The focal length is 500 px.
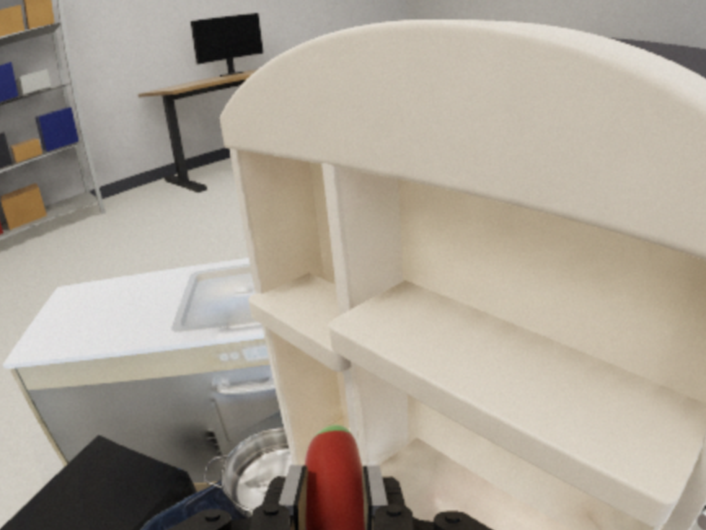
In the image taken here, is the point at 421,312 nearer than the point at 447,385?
No

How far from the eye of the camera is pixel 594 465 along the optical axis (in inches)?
4.42

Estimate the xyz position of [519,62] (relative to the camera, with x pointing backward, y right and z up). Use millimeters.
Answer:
(-106, 39, 48)

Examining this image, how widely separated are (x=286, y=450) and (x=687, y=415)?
15.52 inches

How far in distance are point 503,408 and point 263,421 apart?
0.88 metres

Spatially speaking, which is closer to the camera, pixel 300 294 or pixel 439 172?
pixel 439 172

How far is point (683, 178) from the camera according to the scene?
8.7 centimetres

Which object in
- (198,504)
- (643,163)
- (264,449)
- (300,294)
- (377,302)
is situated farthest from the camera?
(264,449)

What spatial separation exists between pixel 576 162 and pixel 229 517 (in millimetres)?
139

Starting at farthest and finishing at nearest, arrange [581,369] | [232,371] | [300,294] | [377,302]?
[232,371] > [300,294] > [377,302] > [581,369]

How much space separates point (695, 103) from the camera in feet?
0.26

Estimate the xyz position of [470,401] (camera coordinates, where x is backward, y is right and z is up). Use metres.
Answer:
(-0.141, 0.035, -0.040)

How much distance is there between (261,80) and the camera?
186 millimetres

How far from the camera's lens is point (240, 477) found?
0.42 metres

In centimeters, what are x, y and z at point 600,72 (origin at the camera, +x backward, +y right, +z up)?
(-9.3, 5.3, 4.2)

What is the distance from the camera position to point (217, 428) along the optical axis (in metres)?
0.94

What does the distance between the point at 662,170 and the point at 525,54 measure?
41 millimetres

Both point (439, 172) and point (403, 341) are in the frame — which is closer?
point (439, 172)

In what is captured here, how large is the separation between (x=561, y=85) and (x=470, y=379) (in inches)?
3.61

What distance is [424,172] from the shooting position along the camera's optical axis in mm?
142

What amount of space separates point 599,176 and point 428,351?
0.09 m

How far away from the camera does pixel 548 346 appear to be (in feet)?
0.53

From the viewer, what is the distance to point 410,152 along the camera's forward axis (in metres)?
0.14
